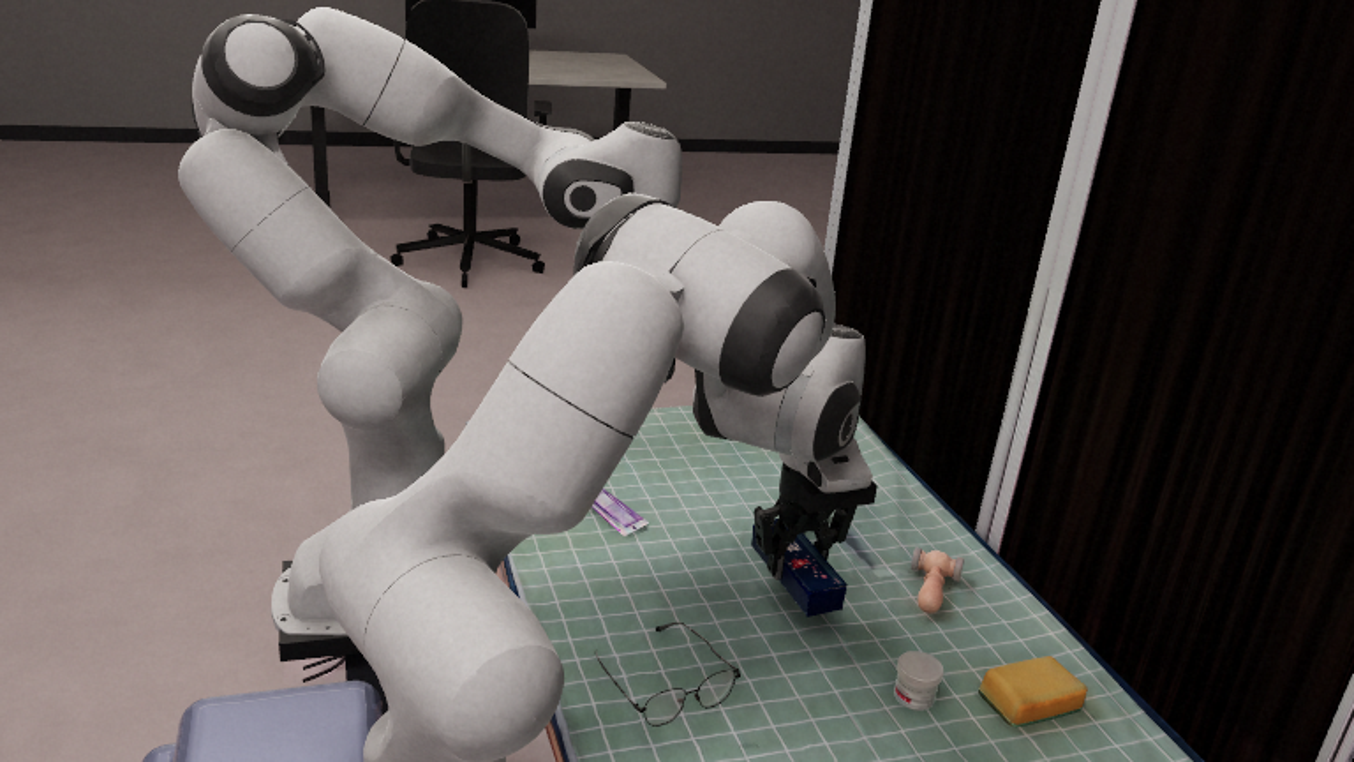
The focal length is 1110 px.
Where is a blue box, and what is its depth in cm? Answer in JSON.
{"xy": [811, 597], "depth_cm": 136.3}
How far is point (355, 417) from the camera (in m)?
1.16
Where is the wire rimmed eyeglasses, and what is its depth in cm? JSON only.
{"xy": [656, 711], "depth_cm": 123.4}
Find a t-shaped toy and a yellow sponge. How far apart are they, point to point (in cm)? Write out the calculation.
T-shaped toy: pixel (924, 561), depth: about 155.9 cm
Yellow sponge: pixel (1016, 695), depth: about 129.4 cm
Gap in the image plane: about 12.3 cm
Depth gap = 155.9 - 129.4 = 26.5 cm
Straight-line distance = sqrt(gap in the image plane^2 + depth gap^2) = sqrt(12.3^2 + 26.5^2) = 29.2 cm
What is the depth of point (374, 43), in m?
1.24
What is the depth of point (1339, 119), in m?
1.20
